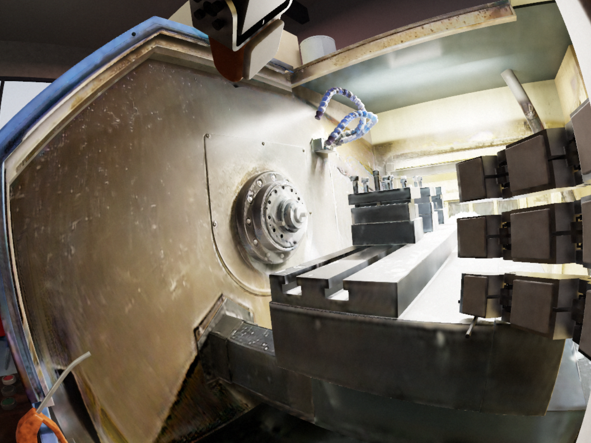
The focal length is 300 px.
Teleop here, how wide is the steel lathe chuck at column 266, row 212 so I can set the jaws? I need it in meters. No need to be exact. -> It measures about 0.14 m.
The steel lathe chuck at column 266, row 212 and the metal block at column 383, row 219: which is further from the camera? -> The steel lathe chuck is farther.
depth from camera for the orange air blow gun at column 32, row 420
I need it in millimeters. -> Looks like 194 mm.
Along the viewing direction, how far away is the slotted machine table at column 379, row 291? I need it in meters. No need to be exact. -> The camera is 0.22 m from the slotted machine table at column 379, row 291.
